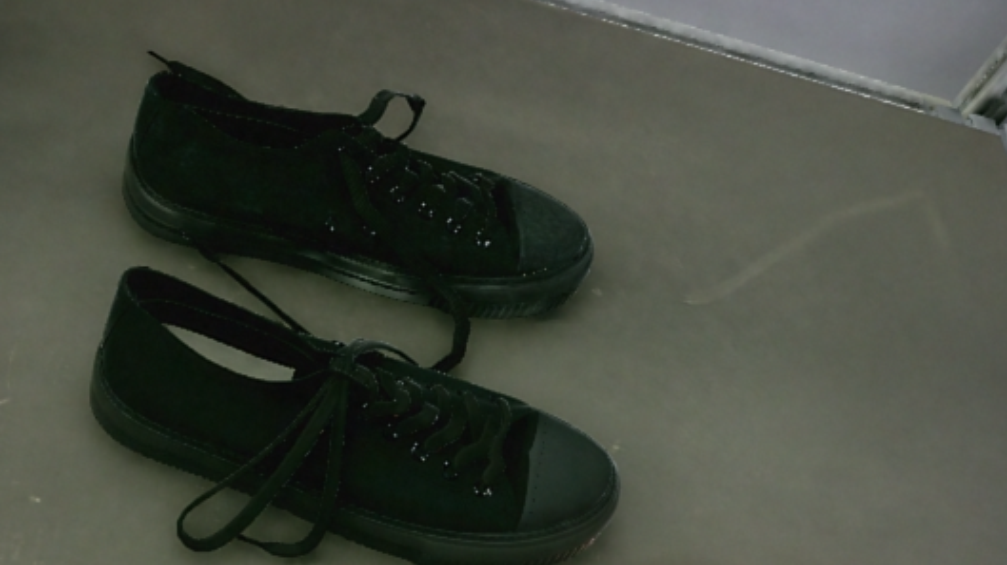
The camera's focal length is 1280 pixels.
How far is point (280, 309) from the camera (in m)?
0.650
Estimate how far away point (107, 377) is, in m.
0.552
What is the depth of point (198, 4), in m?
0.756
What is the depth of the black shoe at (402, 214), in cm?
65.5
